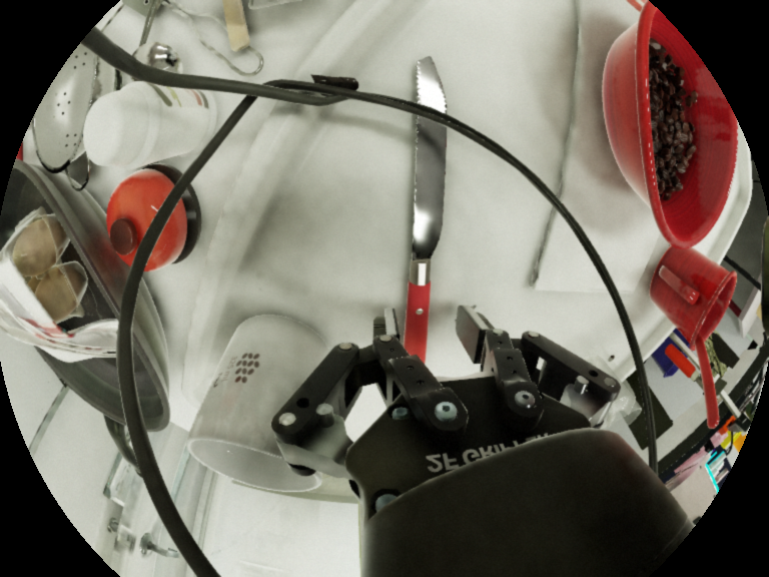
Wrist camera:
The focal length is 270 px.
left/right shift for the surface at (165, 315): left: 21.4 cm
alignment offset from the gripper's centerline to the surface at (429, 360): right: 0.9 cm, down: 4.6 cm
gripper-frame offset to the surface at (508, 278): right: 5.8 cm, up: 2.6 cm, forward: 0.6 cm
